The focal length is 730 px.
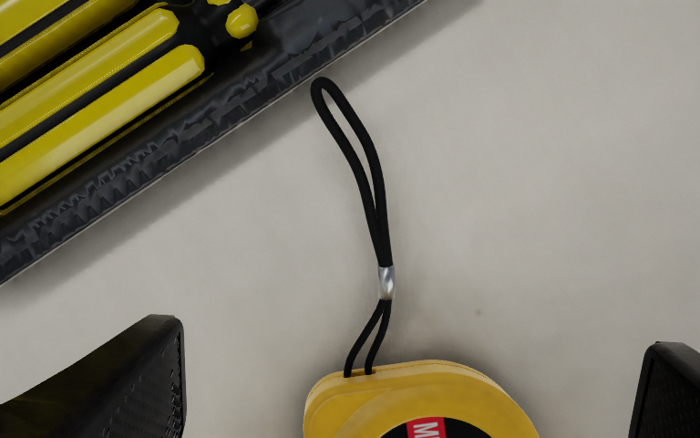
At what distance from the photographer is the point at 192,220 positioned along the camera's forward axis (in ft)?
0.63

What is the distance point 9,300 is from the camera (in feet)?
0.62

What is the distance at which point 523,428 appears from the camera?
172mm

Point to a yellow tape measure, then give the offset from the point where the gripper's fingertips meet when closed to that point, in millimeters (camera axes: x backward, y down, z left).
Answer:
(443, 412), offset (-47, 19, -12)

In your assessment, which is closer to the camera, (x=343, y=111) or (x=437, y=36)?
(x=343, y=111)

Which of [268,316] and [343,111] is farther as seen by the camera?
[268,316]

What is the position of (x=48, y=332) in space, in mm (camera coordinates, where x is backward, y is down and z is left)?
(-191, 29, 78)

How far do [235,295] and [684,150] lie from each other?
12.5 centimetres

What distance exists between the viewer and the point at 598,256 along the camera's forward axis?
0.19 m

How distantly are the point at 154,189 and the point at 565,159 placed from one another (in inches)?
4.26

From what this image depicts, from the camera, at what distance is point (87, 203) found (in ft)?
0.55

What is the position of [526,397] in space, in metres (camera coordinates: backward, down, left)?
(-0.194, 0.047, -0.047)

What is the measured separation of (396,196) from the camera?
193 mm

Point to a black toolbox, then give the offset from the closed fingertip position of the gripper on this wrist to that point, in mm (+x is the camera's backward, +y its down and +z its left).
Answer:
(131, 162), offset (-44, -39, 60)

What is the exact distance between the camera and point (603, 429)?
195 mm

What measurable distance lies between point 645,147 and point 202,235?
0.12 meters

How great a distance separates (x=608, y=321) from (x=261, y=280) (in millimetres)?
92

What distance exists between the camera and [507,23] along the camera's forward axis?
0.19 m
